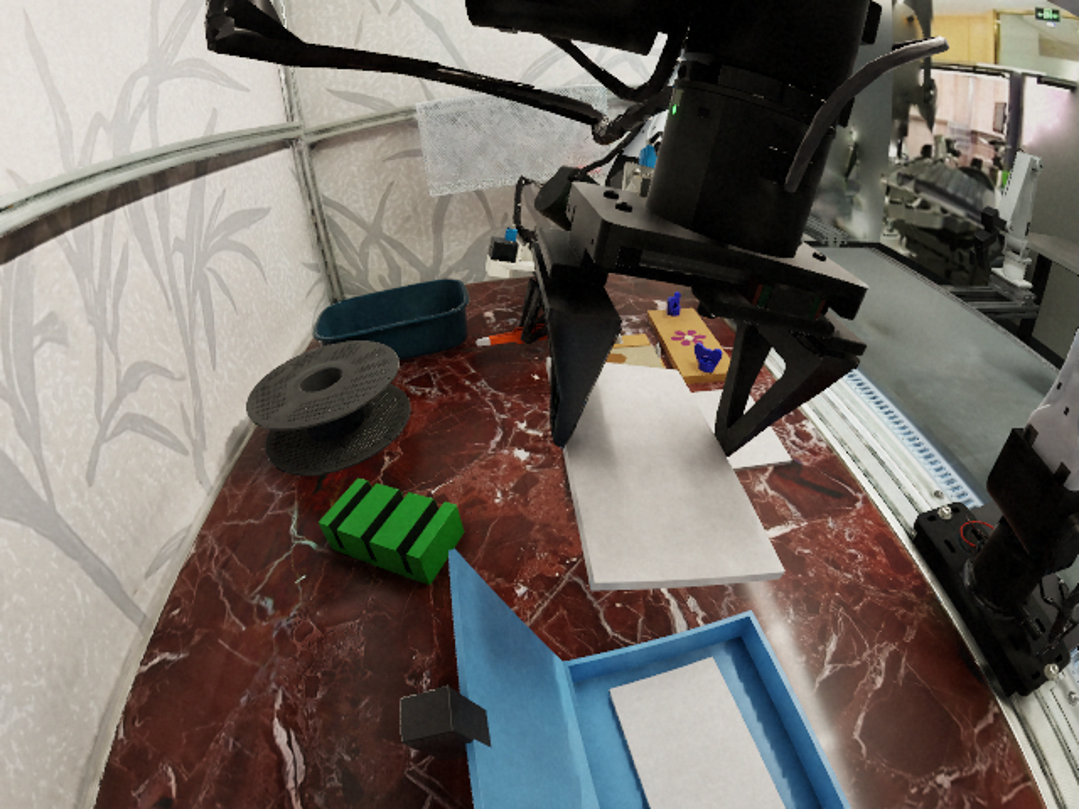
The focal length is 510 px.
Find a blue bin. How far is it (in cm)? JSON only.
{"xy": [427, 312], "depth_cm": 84.2}
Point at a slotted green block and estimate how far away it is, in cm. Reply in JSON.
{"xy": [405, 533], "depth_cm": 39.8}
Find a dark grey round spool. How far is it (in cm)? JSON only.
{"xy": [348, 383], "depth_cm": 55.4}
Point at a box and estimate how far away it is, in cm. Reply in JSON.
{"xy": [523, 703], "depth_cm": 20.1}
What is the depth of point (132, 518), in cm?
39.7
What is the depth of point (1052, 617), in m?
0.241
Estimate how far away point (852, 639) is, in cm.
30.3
